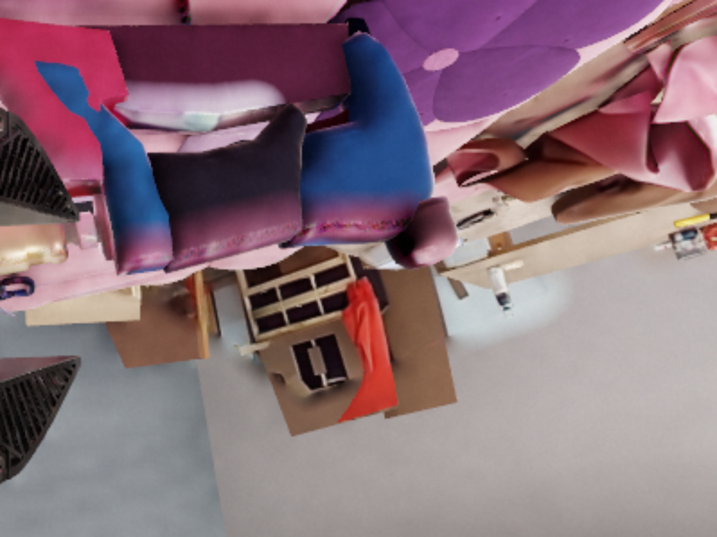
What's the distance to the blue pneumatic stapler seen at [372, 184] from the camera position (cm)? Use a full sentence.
The range from the camera to the blue pneumatic stapler seen at [372, 184] is 27.7 cm.
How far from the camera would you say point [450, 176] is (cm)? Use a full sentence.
In this image, the depth of point [450, 176] is roughly 91.4 cm.
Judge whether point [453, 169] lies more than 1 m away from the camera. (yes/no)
no
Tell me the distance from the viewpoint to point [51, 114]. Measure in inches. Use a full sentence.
Point [51, 114] lies at roughly 8.2 in from the camera.
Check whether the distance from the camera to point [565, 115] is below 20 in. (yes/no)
no
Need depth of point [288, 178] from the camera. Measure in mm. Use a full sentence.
Point [288, 178] appears at a camera distance of 252 mm.
